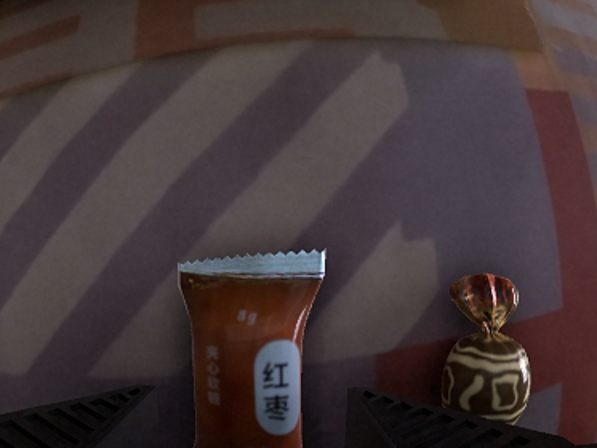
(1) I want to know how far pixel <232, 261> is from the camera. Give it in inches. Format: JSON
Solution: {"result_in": 3.3}
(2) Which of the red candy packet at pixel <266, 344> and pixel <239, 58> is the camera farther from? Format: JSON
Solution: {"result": "pixel <239, 58>"}
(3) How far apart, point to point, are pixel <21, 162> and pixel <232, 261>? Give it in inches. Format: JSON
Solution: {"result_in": 3.0}
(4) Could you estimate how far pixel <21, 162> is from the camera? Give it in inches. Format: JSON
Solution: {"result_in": 3.5}
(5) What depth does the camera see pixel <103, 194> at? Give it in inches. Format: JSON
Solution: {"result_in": 3.5}
